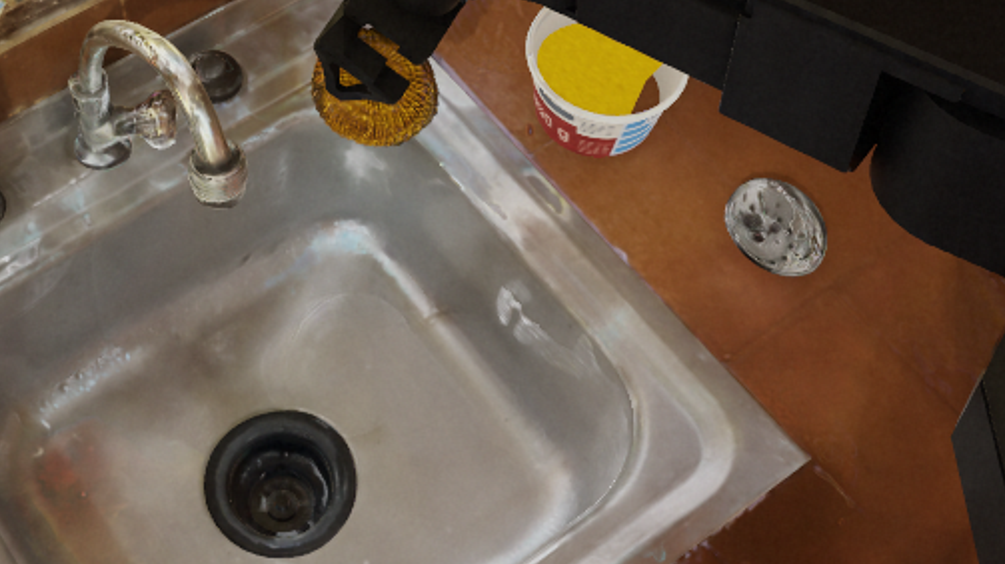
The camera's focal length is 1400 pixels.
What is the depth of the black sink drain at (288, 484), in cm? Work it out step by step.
Actual size ≈ 11.6 cm
Edge pixels: (203, 484), (357, 484)
Size in the image = 357 − 203 = 154 px
Depth = focal length × actual size ÷ size in the image = 1400 × 11.6 ÷ 154 = 105.5 cm
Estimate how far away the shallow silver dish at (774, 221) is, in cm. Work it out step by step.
Actual size ≈ 7.3 cm
Edge pixels: (727, 202), (825, 250)
Size in the image = √((825 − 727)² + (250 − 202)²) = 109 px
Depth = focal length × actual size ÷ size in the image = 1400 × 7.3 ÷ 109 = 93.8 cm
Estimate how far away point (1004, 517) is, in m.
0.557
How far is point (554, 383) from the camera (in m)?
1.036
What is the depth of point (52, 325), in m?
1.049
